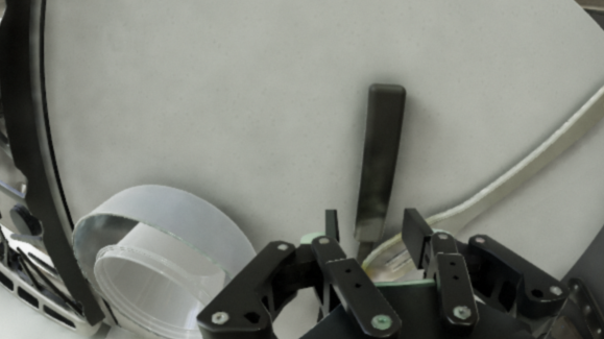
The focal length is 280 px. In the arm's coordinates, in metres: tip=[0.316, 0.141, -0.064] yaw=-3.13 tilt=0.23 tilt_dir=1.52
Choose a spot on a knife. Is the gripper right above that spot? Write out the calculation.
Knife: at (577, 292)
Going straight down, the gripper lands at: (364, 198)
Error right in the picture ≈ 0.312 m
Error up in the picture ≈ -0.139 m
Picture right, in the arm's axes = (cos(yaw), sin(yaw)) = (cos(-3.13), sin(-3.13)) = (-1.000, -0.012)
Picture up, in the arm's axes = (-sin(yaw), cos(yaw)) = (0.012, -1.000)
Move = error right * picture right + error up * picture up = 0.312 * (-1.000, -0.012) + (-0.139) * (0.012, -1.000) = (-0.314, 0.135) m
Goal = tip + move = (0.316, 0.141) + (-0.314, 0.135) = (0.002, 0.276) m
Length of the move = sqrt((-0.314)^2 + 0.135^2) = 0.342 m
Lined up (within 0.02 m)? 0.342 >= 0.02, so no
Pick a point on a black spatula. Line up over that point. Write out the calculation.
Black spatula: at (387, 130)
Going straight down, the gripper lands at: (364, 198)
Error right in the picture ≈ 0.012 m
Error up in the picture ≈ 0.051 m
Picture right, in the arm's axes = (cos(yaw), sin(yaw)) = (cos(-3.13), sin(-3.13)) = (-1.000, -0.012)
Picture up, in the arm's axes = (-sin(yaw), cos(yaw)) = (0.012, -1.000)
Move = error right * picture right + error up * picture up = 0.012 * (-1.000, -0.012) + 0.051 * (0.012, -1.000) = (-0.011, -0.051) m
Goal = tip + move = (0.316, 0.141) + (-0.011, -0.051) = (0.305, 0.090) m
Length of the move = sqrt((-0.011)^2 + (-0.051)^2) = 0.052 m
Lined up before the move (within 0.02 m)? 0.052 >= 0.02, so no
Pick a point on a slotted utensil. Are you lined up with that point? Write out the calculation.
Slotted utensil: at (448, 220)
Going straight down, the gripper lands at: (364, 198)
Error right in the picture ≈ 0.073 m
Error up in the picture ≈ -0.025 m
Picture right, in the arm's axes = (cos(yaw), sin(yaw)) = (cos(-3.13), sin(-3.13)) = (-1.000, -0.012)
Picture up, in the arm's axes = (-sin(yaw), cos(yaw)) = (0.012, -1.000)
Move = error right * picture right + error up * picture up = 0.073 * (-1.000, -0.012) + (-0.025) * (0.012, -1.000) = (-0.073, 0.024) m
Goal = tip + move = (0.316, 0.141) + (-0.073, 0.024) = (0.243, 0.165) m
Length of the move = sqrt((-0.073)^2 + 0.024^2) = 0.077 m
Lined up (within 0.02 m)? 0.077 >= 0.02, so no
